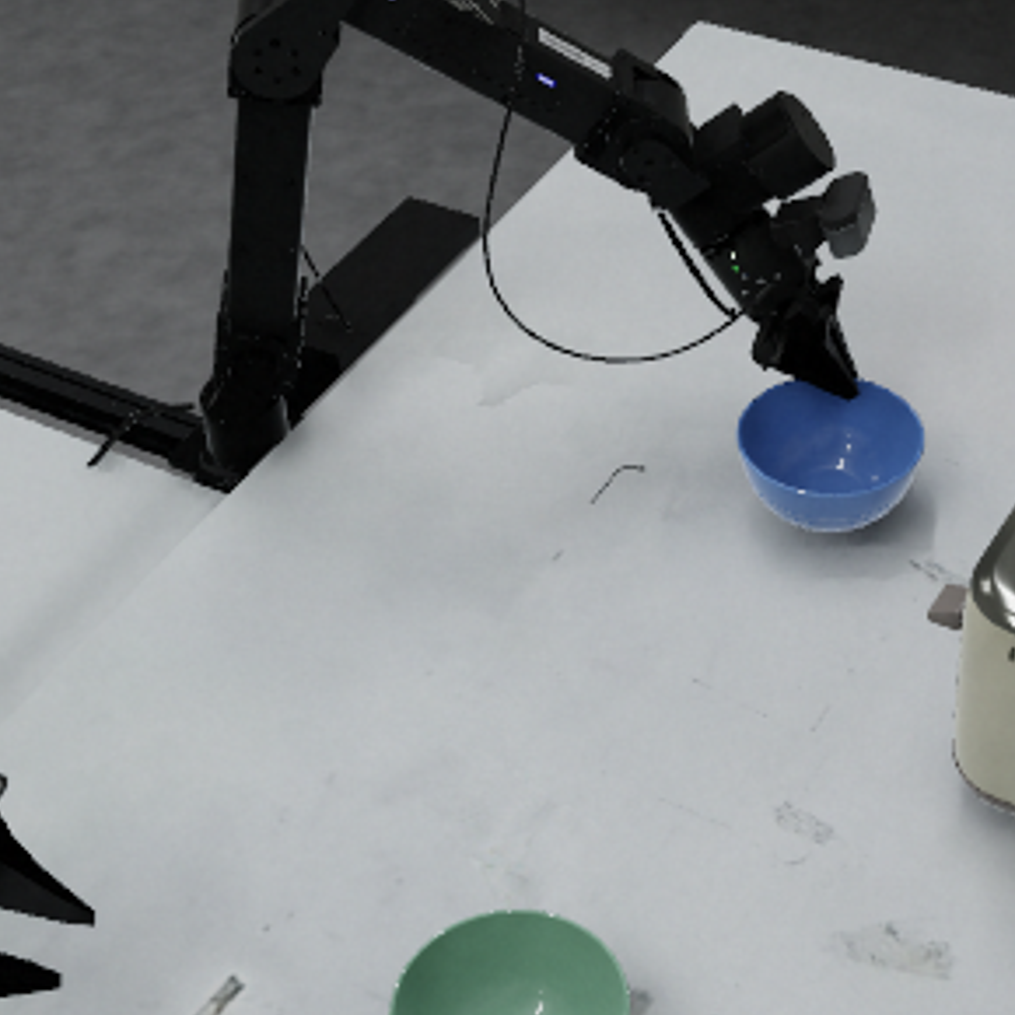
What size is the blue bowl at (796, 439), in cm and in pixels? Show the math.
True size ≈ 12.8 cm
Edge pixels: (739, 455), (923, 455)
Size in pixels = 923 − 739 = 184 px
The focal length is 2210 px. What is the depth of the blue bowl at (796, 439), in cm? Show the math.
Distance = focal length × true size ÷ size in pixels = 2210 × 12.8 ÷ 184 = 153.7 cm
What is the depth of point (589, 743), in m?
1.41
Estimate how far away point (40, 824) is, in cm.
137.7
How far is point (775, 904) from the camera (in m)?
1.31
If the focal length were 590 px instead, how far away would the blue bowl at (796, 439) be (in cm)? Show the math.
Distance = focal length × true size ÷ size in pixels = 590 × 12.8 ÷ 184 = 41.0 cm
